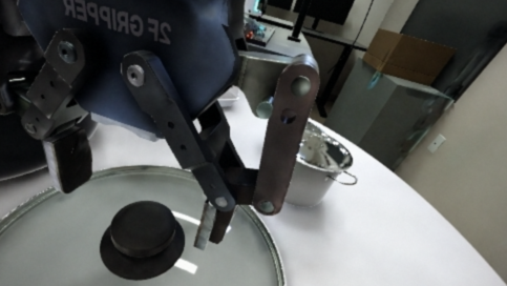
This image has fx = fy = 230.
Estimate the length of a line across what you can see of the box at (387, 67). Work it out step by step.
Physical span ~ 54.6 cm
Opposite edges: (362, 58), (431, 83)
Apparent span = sqrt((431 - 362)**2 + (83 - 58)**2) = 73 px
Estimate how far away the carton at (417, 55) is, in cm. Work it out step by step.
Physical span ~ 53.7 cm
Opposite edges: (370, 42), (446, 63)
Apparent span = sqrt((446 - 370)**2 + (63 - 42)**2) = 79 px
Depth = focal length * physical span / apparent span = 230 * 53.7 / 79 = 156.3 cm
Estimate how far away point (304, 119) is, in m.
0.07
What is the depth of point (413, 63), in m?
1.49
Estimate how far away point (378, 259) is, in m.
0.26
